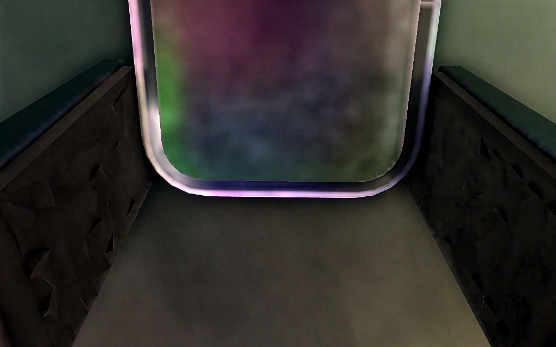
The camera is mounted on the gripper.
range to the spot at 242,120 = 7 centimeters
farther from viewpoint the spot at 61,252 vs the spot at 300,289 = the spot at 300,289
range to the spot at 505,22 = 8 centimeters
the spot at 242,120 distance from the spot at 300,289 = 5 centimeters
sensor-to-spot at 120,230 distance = 7 centimeters
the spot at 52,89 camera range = 8 centimeters
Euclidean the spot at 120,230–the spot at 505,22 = 8 centimeters
